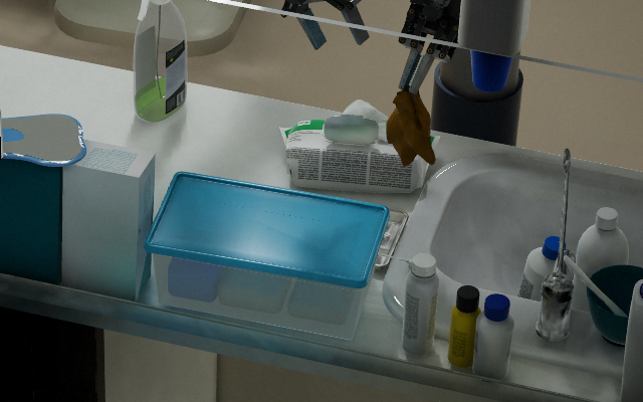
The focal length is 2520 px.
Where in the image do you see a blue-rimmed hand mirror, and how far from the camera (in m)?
(39, 147), 3.746 m

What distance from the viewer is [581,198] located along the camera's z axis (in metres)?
4.108

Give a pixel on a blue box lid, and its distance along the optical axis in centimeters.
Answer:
(210,233), 378.0 centimeters

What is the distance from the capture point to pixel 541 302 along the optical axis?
3.776 m

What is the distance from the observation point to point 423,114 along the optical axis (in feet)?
12.538

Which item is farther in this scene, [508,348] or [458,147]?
[458,147]

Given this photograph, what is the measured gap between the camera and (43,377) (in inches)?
155.32

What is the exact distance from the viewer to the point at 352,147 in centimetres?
405.5

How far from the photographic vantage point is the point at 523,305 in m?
3.848

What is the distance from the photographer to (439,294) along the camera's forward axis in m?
3.859

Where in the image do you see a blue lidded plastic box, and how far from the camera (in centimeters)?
[235, 286], 377.3 centimeters

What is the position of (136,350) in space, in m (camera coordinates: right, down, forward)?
(-0.298, 0.240, 4.062)

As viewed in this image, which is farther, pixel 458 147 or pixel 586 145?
pixel 586 145

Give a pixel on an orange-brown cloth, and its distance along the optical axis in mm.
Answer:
(417,132), 3813 mm

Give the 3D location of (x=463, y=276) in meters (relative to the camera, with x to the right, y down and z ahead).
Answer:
(0.228, 0.121, 4.042)

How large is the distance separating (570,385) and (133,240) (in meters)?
0.685

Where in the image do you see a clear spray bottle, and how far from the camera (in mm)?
(154,106), 4173 mm

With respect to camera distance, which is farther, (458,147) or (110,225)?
(458,147)

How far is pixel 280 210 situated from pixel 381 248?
0.215m

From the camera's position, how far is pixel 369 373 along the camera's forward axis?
12.415 ft

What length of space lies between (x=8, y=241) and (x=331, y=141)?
1.853 feet

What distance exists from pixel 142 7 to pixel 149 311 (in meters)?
0.536
